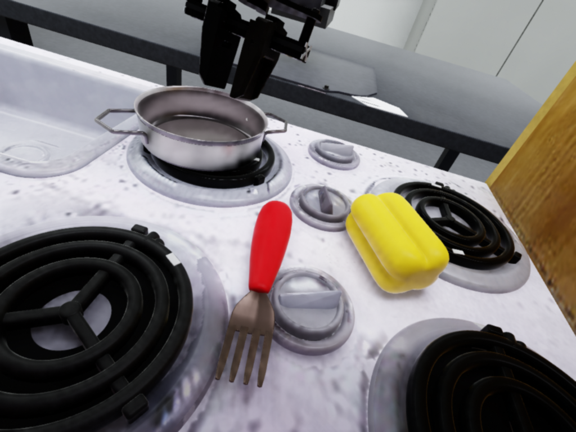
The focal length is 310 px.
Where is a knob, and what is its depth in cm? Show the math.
Pixel: (343, 152)
Opposite edges: (307, 147), (359, 161)
Size in the image = sqrt((359 - 307)^2 + (161 - 147)^2) = 54 px
Real size ≈ 5.4 cm
Depth = focal length * real size / size in the image = 310 * 5.4 / 54 = 31.0 cm
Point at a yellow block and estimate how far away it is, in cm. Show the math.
Pixel: (406, 239)
Opposite edges: (355, 199), (429, 286)
Size in the image = sqrt((429 - 355)^2 + (286 - 199)^2) = 114 px
Real size ≈ 7.0 cm
Depth = focal length * real size / size in the image = 310 * 7.0 / 114 = 19.0 cm
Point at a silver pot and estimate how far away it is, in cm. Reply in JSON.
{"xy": [173, 124], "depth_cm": 27.1}
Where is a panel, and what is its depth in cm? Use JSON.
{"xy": [543, 112], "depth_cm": 29.8}
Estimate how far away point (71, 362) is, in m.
0.12
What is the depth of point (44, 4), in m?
0.51
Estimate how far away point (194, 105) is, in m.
0.29
